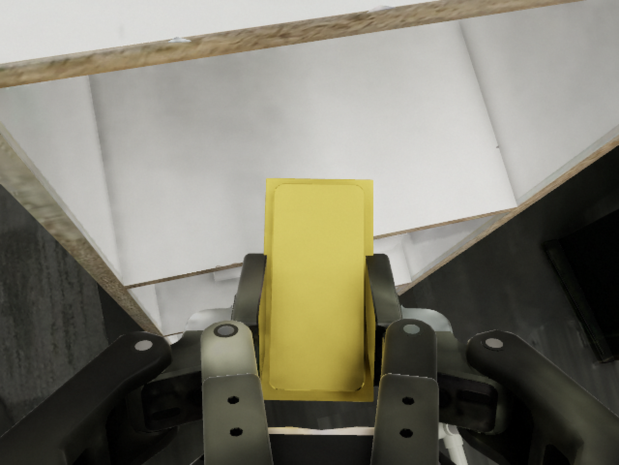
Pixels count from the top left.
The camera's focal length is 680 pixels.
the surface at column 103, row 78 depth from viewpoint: 49.2cm
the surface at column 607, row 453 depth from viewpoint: 12.6cm
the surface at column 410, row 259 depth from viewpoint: 77.9cm
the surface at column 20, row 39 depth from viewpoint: 17.4cm
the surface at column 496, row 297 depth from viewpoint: 164.1cm
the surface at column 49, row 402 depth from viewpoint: 13.9cm
